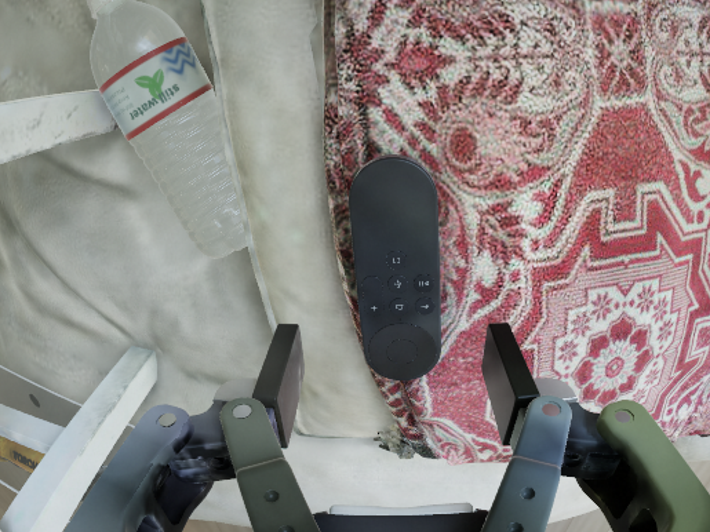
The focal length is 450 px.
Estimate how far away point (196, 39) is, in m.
0.29
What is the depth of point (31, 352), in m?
0.35
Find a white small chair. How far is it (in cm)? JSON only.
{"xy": [19, 528], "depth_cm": 15.6}
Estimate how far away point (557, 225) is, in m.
0.20
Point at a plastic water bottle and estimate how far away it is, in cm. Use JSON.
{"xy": [168, 94], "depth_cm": 23.0}
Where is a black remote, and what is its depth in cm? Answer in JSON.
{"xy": [401, 195], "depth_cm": 18.7}
